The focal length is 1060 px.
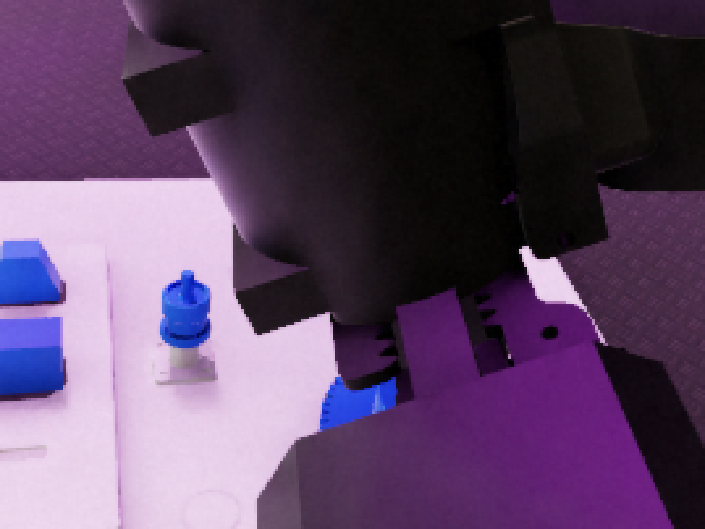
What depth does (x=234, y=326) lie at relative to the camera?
0.347 m

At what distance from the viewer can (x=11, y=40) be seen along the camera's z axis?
0.495m

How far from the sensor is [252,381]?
1.076 ft

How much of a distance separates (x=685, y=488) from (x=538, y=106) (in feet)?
0.191

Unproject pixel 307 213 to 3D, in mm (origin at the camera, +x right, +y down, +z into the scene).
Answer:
(-6, -8, 163)

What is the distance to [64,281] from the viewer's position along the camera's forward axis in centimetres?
34.1

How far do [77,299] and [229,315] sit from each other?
0.152ft

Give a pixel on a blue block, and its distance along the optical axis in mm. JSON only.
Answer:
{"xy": [40, 281], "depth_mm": 328}

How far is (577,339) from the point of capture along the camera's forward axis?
6.49 inches

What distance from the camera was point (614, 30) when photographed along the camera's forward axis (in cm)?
15.4

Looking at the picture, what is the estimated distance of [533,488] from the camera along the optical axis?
13.2 cm

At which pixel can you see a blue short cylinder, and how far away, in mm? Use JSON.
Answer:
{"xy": [195, 310], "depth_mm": 311}

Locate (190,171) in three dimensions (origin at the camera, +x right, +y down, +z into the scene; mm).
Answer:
(-63, -37, 427)

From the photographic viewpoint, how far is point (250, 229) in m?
0.176
